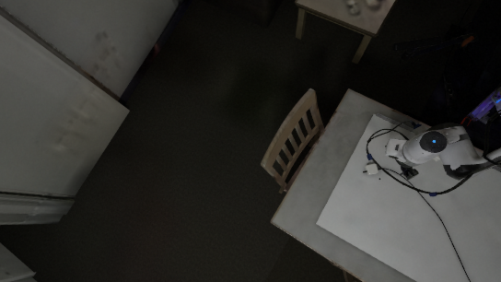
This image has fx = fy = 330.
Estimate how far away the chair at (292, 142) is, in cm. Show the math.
True span: about 42.6 cm
Endpoints: (272, 177), (316, 103)
Apparent span = sqrt((316 - 272)^2 + (177 - 103)^2) = 86 px
Distance = focal length * true span / apparent span = 330 * 42.6 / 86 = 163.5 cm
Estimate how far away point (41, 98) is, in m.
1.85
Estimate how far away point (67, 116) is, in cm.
209.8
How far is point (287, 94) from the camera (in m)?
2.48
